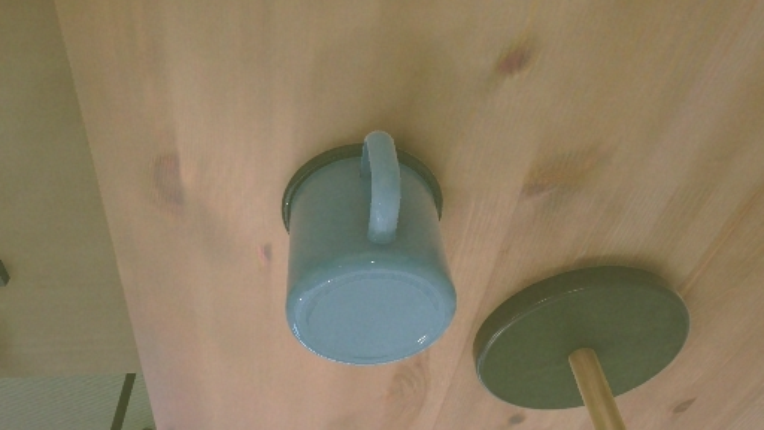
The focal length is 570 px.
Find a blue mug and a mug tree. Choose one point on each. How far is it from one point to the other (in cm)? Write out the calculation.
Blue mug: at (334, 223), depth: about 25.8 cm
Mug tree: at (581, 360), depth: about 40.2 cm
Gap in the image plane: about 19.1 cm
Depth gap = 40.2 - 25.8 = 14.4 cm
Straight-line distance = sqrt(gap in the image plane^2 + depth gap^2) = sqrt(19.1^2 + 14.4^2) = 23.9 cm
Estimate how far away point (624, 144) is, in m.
0.31
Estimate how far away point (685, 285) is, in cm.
39.8
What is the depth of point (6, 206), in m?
0.50
